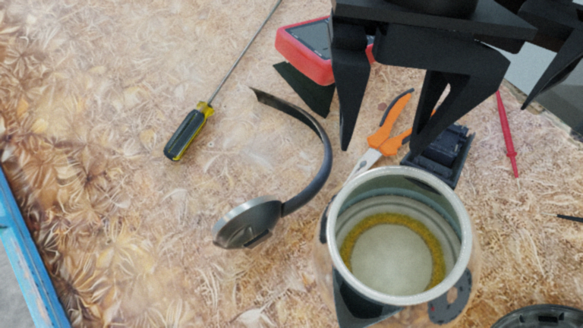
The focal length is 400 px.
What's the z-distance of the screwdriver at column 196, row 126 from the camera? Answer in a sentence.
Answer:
I'd say 56.7 cm.
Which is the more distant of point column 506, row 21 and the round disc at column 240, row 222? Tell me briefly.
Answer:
Farther: the round disc at column 240, row 222
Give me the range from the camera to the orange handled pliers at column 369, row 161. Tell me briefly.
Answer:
51.1 cm or so.
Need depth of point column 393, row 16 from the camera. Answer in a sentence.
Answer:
Point column 393, row 16 sits about 19.6 cm away.
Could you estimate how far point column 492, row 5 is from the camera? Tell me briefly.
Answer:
Maybe 23.1 cm.
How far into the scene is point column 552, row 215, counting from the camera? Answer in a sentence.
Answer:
I'd estimate 44.5 cm.
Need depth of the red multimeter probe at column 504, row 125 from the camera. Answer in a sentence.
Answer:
The camera is 49.2 cm from the red multimeter probe at column 504, row 125.
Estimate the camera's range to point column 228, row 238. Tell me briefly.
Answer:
Roughly 43.9 cm from the viewpoint.
